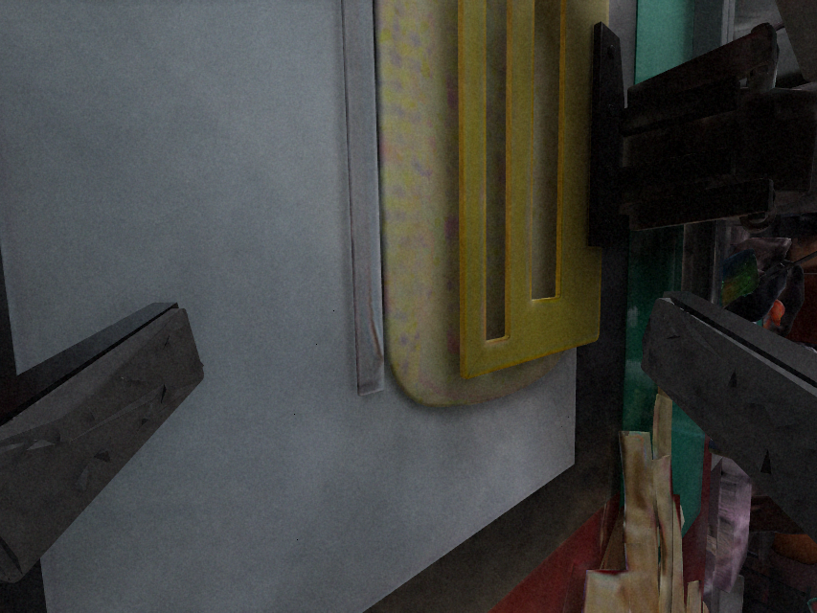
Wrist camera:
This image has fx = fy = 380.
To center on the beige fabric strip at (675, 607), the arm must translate right.
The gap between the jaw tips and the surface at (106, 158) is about ten centimetres.
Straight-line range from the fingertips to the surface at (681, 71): twenty-five centimetres.
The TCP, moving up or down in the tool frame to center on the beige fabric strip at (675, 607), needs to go thirty-one centimetres down.
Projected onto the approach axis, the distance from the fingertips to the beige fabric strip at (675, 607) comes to twelve centimetres.
